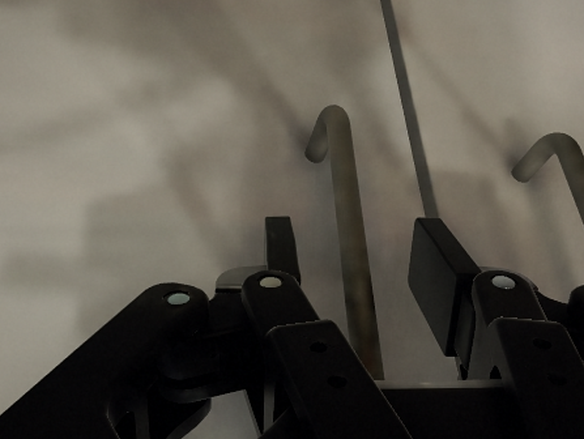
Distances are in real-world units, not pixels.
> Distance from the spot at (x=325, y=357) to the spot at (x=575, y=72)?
244 millimeters
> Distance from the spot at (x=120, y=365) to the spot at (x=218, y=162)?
119 millimeters
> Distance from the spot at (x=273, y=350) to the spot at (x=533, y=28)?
256 millimeters
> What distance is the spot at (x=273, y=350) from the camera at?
101 millimeters
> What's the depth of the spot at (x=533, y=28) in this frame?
296 millimeters
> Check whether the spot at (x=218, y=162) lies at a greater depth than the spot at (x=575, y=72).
no
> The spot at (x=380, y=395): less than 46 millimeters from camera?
no
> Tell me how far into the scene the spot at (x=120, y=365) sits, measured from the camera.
97 millimeters
